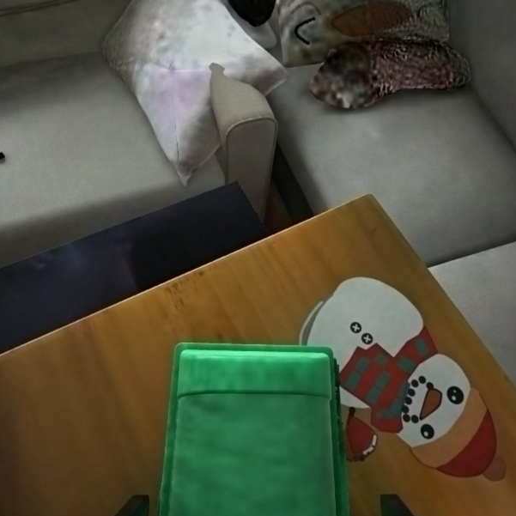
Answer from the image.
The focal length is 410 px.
teleop check: sideways distance from claw to the spot at pixel (142, 492)? Answer: Just about 70 millimeters left.
How should the jaws travel relative to themselves to get to the spot at pixel (483, 433)? Answer: Move the gripper 138 millimeters right, 6 millimeters up and 100 millimeters forward.
Could you work out how far sideways the hand needs to shift to line up with the spot at pixel (355, 488)? Answer: Something like 51 millimeters right.
How far in front of the tool tip does the spot at pixel (142, 492) sit along the tool axis, ignoring sideways offset? Answer: Around 70 millimeters to go.
